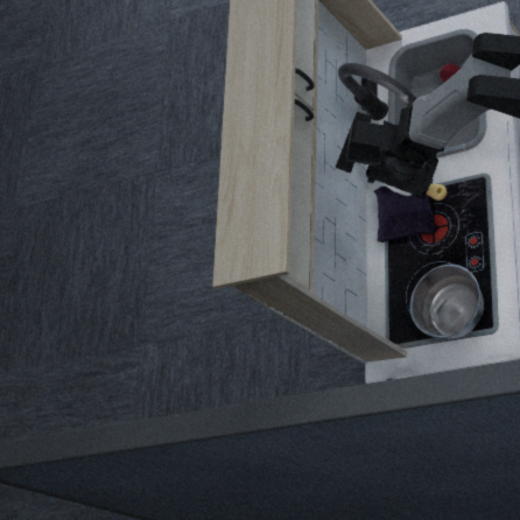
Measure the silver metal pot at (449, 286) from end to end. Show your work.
Real span: about 11.9 cm
Edges: (446, 264), (446, 337)
Apparent span = 337 - 264 = 73 px
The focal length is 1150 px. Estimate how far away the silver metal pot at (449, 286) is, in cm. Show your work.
Depth = focal length * real span / apparent span = 1150 * 11.9 / 73 = 187.5 cm
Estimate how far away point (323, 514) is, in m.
2.202
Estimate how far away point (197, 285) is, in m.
2.931
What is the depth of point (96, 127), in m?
3.343
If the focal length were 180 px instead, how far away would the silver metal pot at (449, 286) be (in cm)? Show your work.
Depth = focal length * real span / apparent span = 180 * 11.9 / 73 = 29.3 cm
